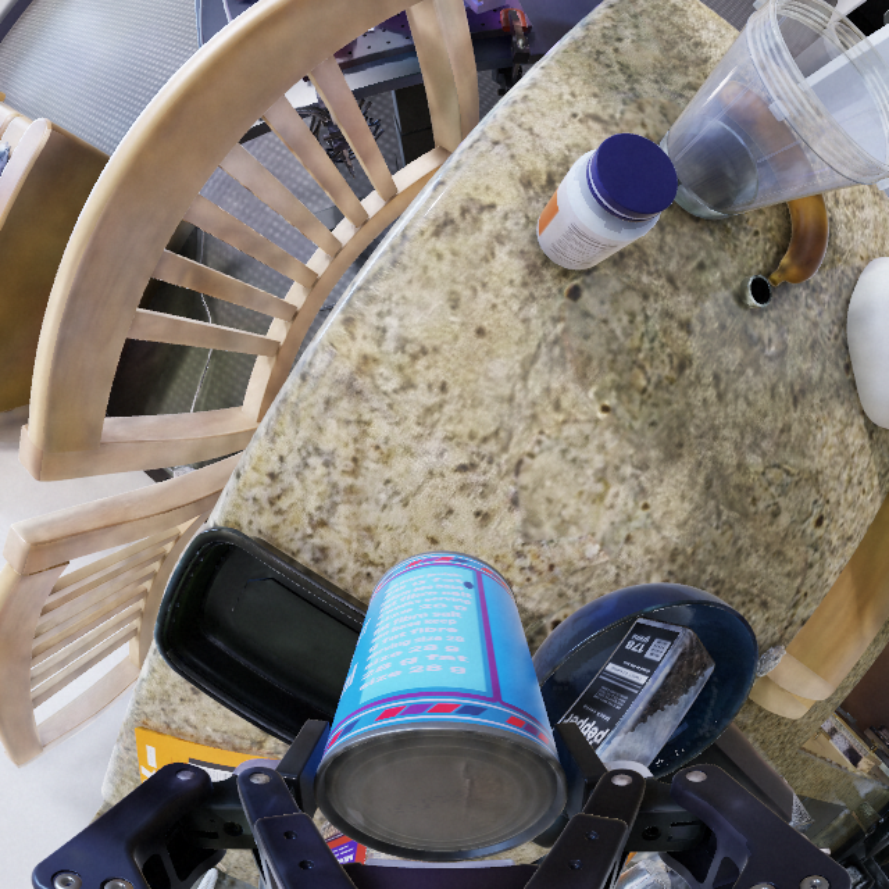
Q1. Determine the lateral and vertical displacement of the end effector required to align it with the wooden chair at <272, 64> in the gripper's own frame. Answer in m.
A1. 0.107 m to the left, 0.347 m up

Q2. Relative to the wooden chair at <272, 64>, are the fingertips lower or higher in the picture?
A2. lower

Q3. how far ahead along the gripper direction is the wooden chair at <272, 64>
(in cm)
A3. approx. 1.5 cm

